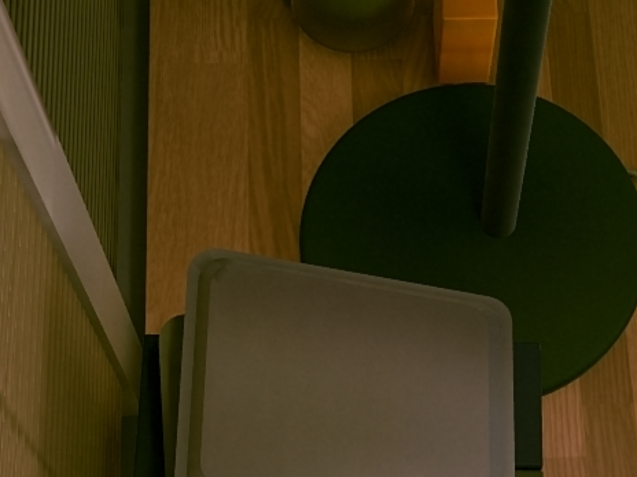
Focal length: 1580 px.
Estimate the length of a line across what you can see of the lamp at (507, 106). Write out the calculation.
Actual size ≈ 3.1 cm
Edges: (492, 105), (533, 110)
Size in the image = sqrt((533 - 492)^2 + (110 - 105)^2) = 41 px
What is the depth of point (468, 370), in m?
1.008
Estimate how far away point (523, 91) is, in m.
1.152
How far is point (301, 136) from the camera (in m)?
1.477
